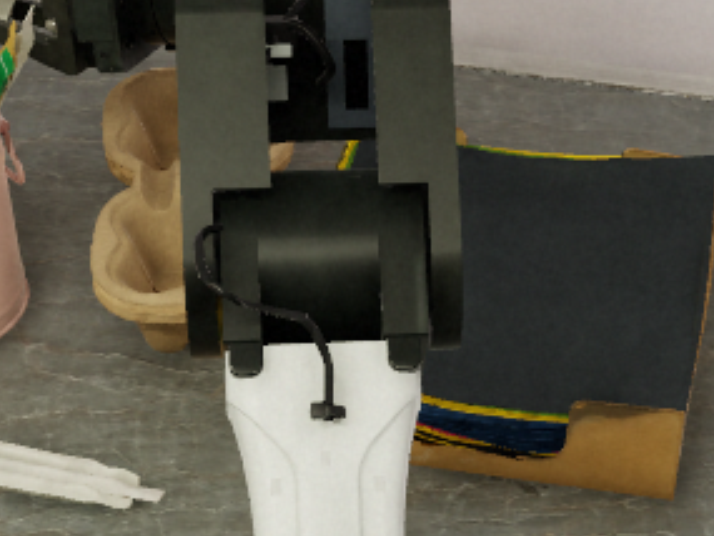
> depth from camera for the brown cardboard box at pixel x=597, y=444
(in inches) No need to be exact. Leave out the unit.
37
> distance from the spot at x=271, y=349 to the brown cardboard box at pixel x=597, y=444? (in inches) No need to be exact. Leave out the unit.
13
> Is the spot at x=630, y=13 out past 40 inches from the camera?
yes
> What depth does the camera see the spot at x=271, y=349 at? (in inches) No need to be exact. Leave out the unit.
25
